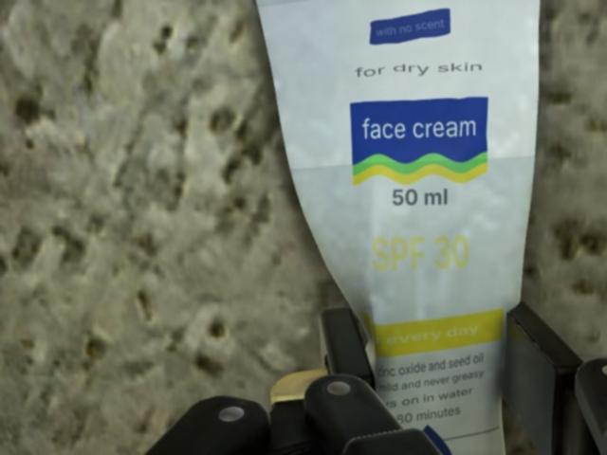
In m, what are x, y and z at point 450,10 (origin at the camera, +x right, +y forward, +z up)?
(0.031, 0.148, 0.046)

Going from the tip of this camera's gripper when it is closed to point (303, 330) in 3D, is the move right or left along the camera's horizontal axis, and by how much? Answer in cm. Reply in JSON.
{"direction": "left", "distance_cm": 2.8}

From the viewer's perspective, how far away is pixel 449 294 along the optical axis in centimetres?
15.2

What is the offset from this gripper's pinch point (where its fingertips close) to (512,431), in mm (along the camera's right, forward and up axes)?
(28, 21, -28)

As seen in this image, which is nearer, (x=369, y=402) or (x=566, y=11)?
(x=369, y=402)

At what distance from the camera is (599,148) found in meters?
0.167

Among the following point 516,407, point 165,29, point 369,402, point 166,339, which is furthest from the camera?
point 166,339

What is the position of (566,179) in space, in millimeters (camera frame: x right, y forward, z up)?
(63, 170, 12)

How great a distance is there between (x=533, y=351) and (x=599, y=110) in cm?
6.2

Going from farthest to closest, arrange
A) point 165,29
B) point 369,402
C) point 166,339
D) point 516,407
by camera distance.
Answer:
1. point 166,339
2. point 165,29
3. point 516,407
4. point 369,402

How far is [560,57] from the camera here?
0.163 m

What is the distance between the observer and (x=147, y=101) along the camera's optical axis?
0.181 meters

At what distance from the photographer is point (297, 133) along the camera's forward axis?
0.529 ft

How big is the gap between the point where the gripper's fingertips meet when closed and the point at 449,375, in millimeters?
16

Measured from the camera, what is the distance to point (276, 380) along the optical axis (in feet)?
0.643

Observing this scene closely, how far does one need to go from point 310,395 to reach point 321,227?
0.169ft

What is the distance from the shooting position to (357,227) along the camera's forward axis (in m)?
0.153

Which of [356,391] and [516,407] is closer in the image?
[356,391]

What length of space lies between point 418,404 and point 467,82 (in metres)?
0.070

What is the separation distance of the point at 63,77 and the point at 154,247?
50 millimetres

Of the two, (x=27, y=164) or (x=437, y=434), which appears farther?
(x=27, y=164)

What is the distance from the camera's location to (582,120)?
166mm

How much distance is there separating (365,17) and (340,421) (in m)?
0.087

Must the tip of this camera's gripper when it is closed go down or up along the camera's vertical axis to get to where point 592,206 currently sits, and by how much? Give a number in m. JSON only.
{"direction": "up", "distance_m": 0.032}

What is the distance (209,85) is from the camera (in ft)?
0.582

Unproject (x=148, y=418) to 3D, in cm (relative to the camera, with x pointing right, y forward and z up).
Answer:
(-4.5, 20.6, -5.6)
